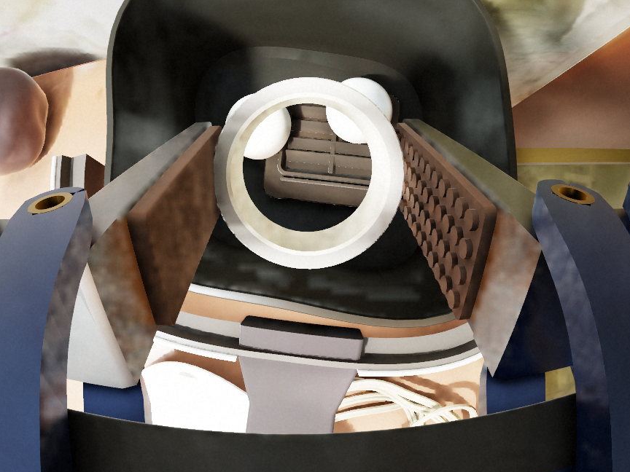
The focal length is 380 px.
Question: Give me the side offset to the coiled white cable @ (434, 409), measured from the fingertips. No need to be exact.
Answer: 8 cm right, approximately.

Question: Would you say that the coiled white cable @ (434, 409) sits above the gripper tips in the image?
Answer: No.

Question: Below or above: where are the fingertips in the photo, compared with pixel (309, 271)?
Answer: In the photo, the fingertips are above pixel (309, 271).

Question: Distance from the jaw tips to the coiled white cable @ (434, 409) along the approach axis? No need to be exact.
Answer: I'd say 4 cm.

